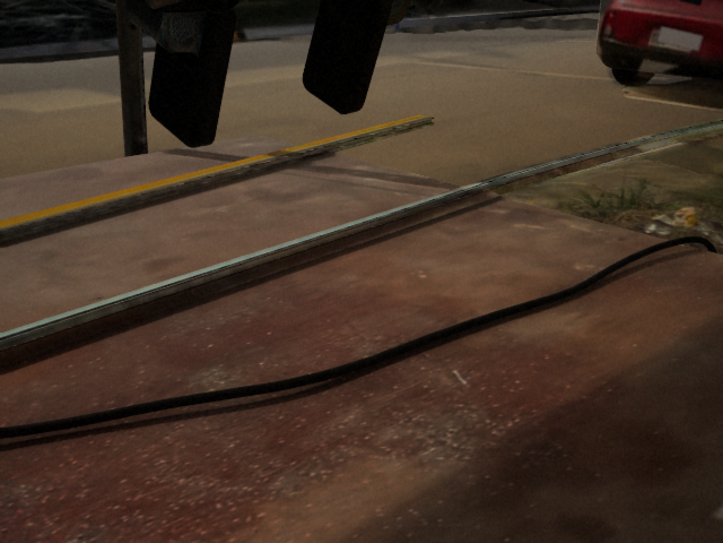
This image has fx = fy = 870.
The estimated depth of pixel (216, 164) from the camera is 52.1 inches.
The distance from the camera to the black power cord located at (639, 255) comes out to 35.1 inches.
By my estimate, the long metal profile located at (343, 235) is 38.0 inches from the camera.
